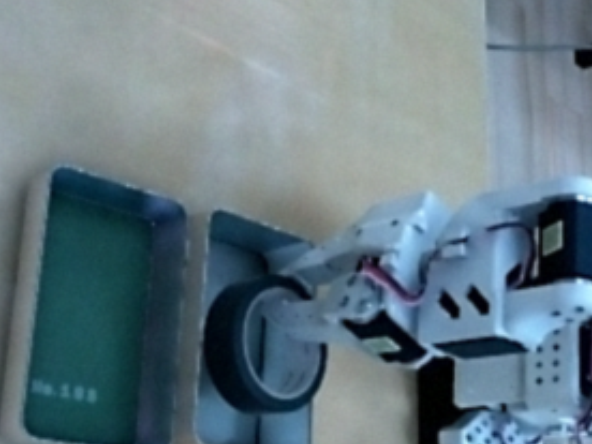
Depth to point (292, 378), please.
[a] 290mm [b] 551mm
[b] 551mm
Find the depth of point (303, 380).
[a] 1184mm [b] 803mm [c] 544mm
[c] 544mm
Point (440, 80) is how far from point (303, 380)?
[a] 65mm [b] 139mm [c] 298mm
[c] 298mm
Give an estimate of the distance between point (292, 378) and point (513, 106).
[a] 1892mm [b] 3110mm [c] 5114mm
[a] 1892mm
